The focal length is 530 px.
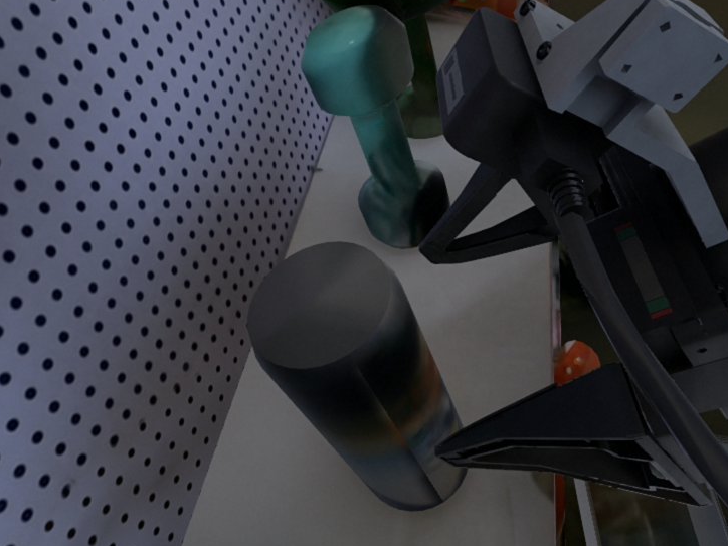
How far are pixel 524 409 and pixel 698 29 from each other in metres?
0.107

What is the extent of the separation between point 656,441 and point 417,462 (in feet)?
0.479

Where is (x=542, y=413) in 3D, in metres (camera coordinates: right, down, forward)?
(0.052, 0.041, 0.154)

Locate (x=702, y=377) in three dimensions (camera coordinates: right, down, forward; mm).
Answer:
(94, 29, 148)

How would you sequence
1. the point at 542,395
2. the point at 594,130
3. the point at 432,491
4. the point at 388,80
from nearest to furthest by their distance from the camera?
the point at 594,130, the point at 542,395, the point at 432,491, the point at 388,80

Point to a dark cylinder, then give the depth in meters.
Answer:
(370,380), 0.199 meters

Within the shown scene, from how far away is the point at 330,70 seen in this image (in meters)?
0.332

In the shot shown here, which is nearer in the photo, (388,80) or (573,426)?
(573,426)

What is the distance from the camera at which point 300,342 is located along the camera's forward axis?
7.75 inches

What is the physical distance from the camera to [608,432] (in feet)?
0.437

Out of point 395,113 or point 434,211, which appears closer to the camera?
point 395,113

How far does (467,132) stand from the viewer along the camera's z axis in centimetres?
13.7

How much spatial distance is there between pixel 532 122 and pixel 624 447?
9.1 centimetres

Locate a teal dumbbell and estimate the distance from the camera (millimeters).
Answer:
(348,65), 327 millimeters

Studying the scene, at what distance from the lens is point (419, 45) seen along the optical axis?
50.1 centimetres

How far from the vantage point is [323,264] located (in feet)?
0.715

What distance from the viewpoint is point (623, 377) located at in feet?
0.449

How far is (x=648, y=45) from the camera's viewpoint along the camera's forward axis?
0.331 ft

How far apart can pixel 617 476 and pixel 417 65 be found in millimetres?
437
